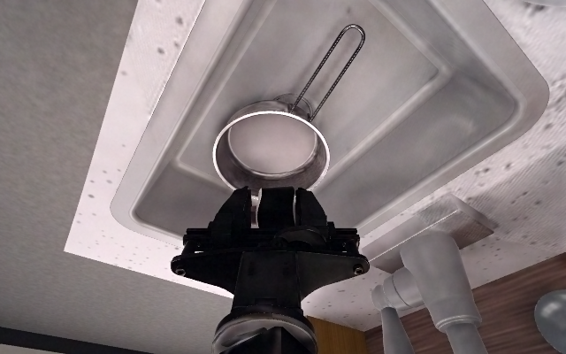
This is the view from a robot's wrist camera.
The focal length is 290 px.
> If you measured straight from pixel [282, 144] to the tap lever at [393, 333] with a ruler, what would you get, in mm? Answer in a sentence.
The distance of pixel [282, 144] from the tap lever at [393, 333] is about 177 mm.
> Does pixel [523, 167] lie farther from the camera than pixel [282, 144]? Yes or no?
no
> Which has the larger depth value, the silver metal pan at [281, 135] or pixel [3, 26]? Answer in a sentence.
In this photo, of the silver metal pan at [281, 135] and pixel [3, 26], the more distant one is pixel [3, 26].
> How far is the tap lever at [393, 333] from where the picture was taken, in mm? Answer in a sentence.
From where the picture was taken, the tap lever at [393, 333] is about 220 mm away.
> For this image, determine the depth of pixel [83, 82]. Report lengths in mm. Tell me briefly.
The camera sees pixel [83, 82] at a depth of 799 mm.
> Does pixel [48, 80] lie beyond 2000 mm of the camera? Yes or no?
no
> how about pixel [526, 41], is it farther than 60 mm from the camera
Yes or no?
yes
